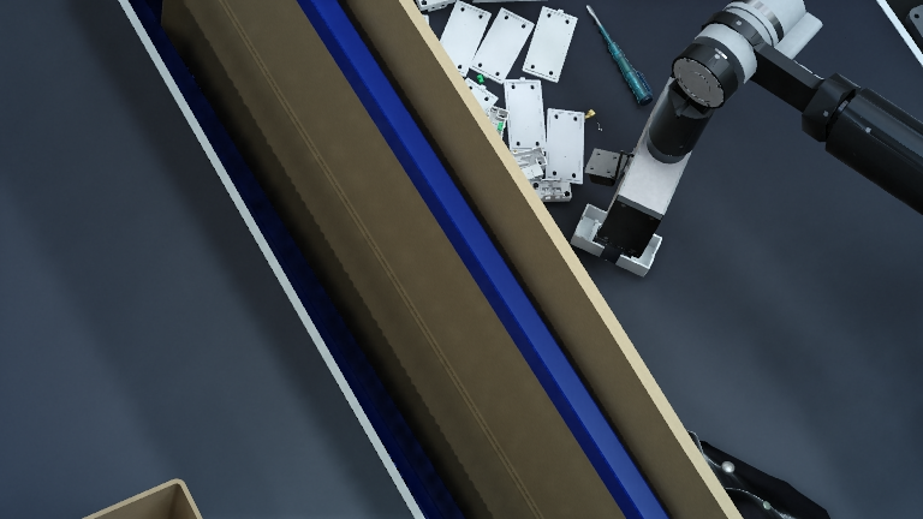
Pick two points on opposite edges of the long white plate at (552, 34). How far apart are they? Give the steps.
Real span ~ 3.6 cm
Edge pixels: (532, 38), (567, 49)
Span in pixels = sqrt((567 - 532)**2 + (49 - 38)**2) = 37 px
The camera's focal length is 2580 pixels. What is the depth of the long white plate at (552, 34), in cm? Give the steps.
Depth = focal length * real span / span in pixels = 2580 * 3.6 / 37 = 251.0 cm
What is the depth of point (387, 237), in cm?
233.6
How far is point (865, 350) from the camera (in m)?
2.44
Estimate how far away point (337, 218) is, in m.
2.44
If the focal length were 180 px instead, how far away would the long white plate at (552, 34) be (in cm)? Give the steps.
Depth = focal length * real span / span in pixels = 180 * 3.6 / 37 = 17.5 cm
